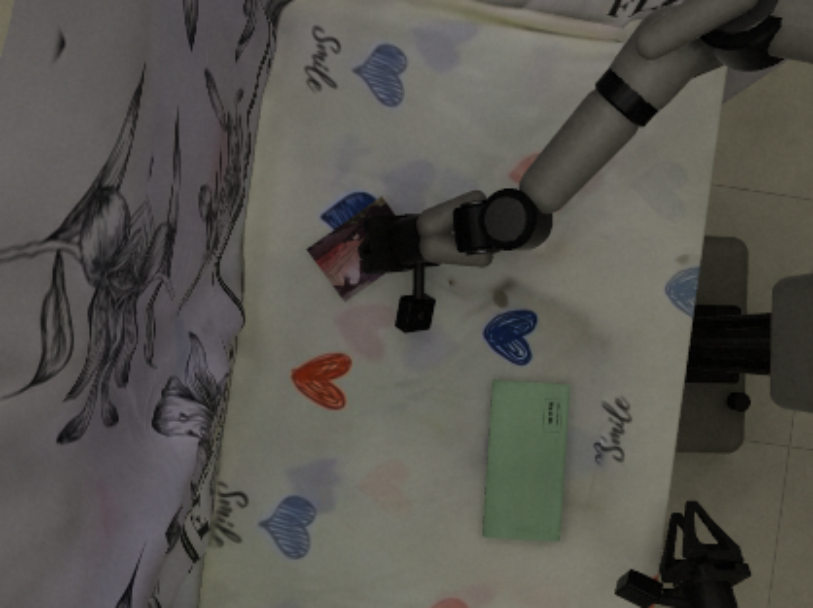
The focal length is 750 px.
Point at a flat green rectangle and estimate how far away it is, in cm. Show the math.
Location: (520, 506)
Opposite edges: (521, 539), (531, 382)
Apparent span = sqrt((531 - 521)^2 + (539 - 382)^2) = 157 px
True span ≈ 21.4 cm
Distance from the camera = focal length * true span / apparent span = 750 * 21.4 / 157 = 102.2 cm
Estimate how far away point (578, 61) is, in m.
1.043
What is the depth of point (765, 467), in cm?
181.2
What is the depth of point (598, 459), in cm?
104.3
